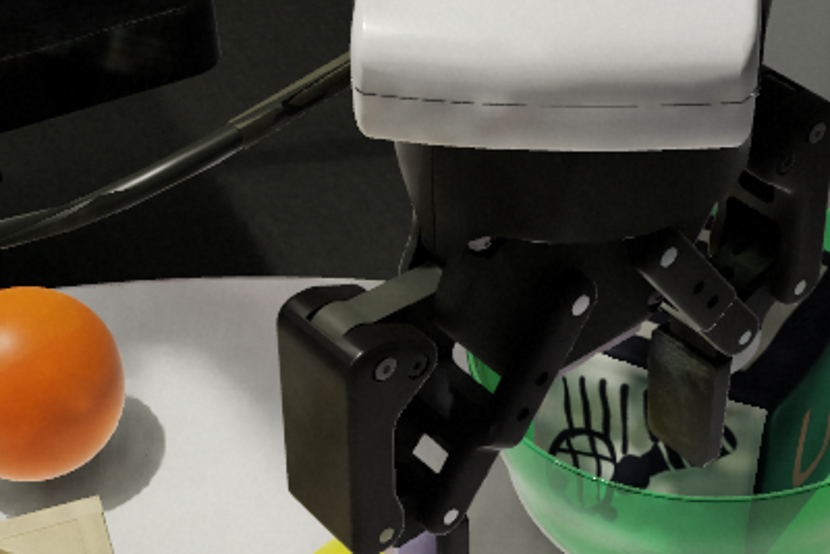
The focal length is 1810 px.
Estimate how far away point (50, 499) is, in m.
0.664
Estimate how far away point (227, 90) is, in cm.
220.6
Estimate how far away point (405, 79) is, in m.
0.277
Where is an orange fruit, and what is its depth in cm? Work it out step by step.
Location: (9, 407)
Opposite edges: (26, 286), (26, 481)
Span in pixels = 481 − 286 = 195 px
Real span ≈ 6.9 cm
Distance from the camera = focal length × real span ÷ span in pixels = 1810 × 6.9 ÷ 195 = 64.0 cm
